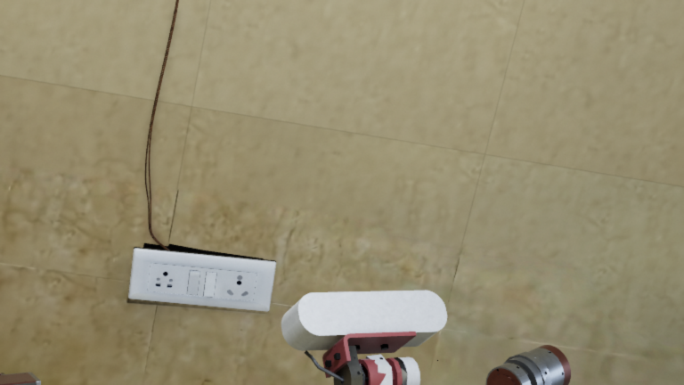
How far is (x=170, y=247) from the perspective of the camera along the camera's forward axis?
8.464ft

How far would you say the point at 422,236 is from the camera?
2.598 meters

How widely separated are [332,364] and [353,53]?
3.221ft

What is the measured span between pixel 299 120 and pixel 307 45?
118 millimetres

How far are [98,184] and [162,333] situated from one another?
272 millimetres

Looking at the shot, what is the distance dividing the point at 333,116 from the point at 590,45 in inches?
15.56

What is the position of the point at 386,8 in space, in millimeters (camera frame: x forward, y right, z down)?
(2443, 64, -268)

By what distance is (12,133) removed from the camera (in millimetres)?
2481

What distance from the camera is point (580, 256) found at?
8.632ft

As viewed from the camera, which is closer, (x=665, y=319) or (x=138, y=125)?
(x=138, y=125)

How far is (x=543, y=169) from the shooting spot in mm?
2566

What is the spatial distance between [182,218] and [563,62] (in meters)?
0.622

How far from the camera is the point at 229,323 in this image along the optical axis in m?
2.636

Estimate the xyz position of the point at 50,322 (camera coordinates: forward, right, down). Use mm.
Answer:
(2614, -455, 202)

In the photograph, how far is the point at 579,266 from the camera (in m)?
2.638

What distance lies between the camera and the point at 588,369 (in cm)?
271.7

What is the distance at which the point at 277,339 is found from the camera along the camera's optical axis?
2.655 metres

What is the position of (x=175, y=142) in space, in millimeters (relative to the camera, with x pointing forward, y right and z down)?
(2505, -250, -75)

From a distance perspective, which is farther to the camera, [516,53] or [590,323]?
[590,323]

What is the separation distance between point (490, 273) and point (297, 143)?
378 millimetres
